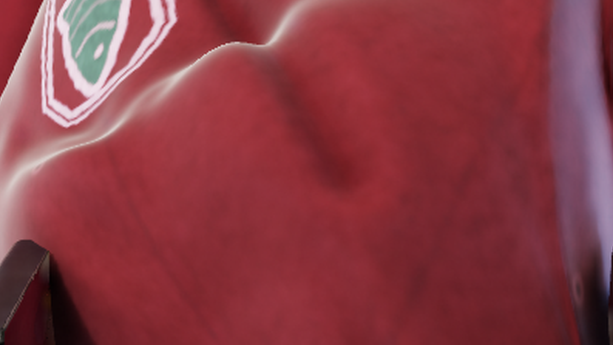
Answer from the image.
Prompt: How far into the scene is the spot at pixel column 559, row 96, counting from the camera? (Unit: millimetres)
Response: 161 millimeters

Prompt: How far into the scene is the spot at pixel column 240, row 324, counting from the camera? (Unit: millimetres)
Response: 155 millimeters

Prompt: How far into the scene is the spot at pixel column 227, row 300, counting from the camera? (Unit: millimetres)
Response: 155 millimeters

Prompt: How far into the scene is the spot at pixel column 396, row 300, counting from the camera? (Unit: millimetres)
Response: 142 millimeters

